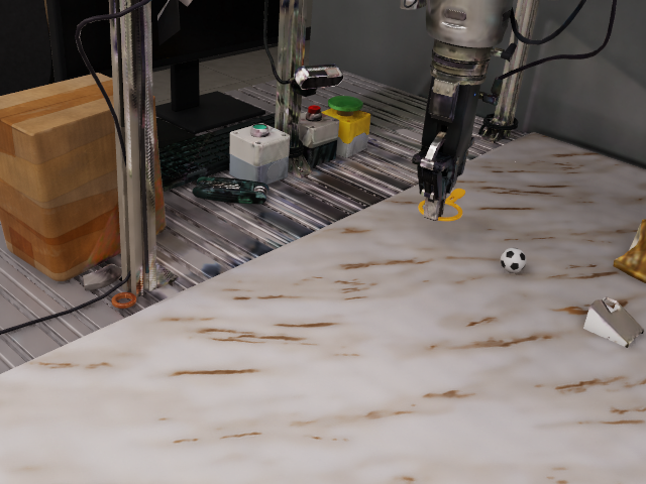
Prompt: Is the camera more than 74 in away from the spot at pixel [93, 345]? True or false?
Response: false

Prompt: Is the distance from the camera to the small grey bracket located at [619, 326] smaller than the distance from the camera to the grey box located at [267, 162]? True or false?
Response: true

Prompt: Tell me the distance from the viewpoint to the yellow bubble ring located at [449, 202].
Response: 42.1 in

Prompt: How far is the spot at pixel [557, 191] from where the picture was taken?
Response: 49.9 in

